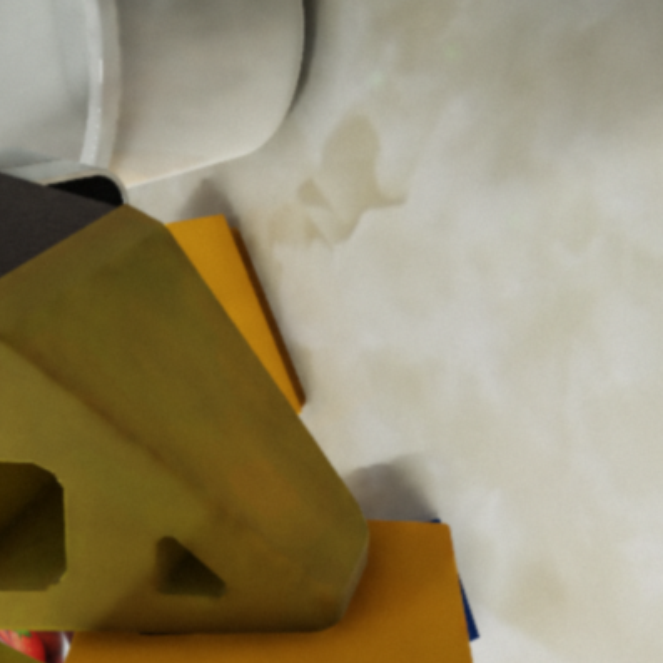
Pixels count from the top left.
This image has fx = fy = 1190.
Looking at this photo, what's the depth of the point at <339, 221>? Round it.
0.31 metres
Looking at this photo, what's the depth of the point at <64, 229>? Round it.
0.11 metres
Looking at this photo, what's the depth of the point at <587, 630>? Round it.
0.27 metres
Looking at this photo, what's the depth of the point at <77, 171>? Round it.
0.18 metres
Looking at this photo, what's the depth of the point at <605, 316>? Round it.
0.24 metres
Looking at this photo, what's the depth of the point at <301, 620>? Round it.
0.09 metres
The point at <279, 279> — depth? Round it.
0.34 metres
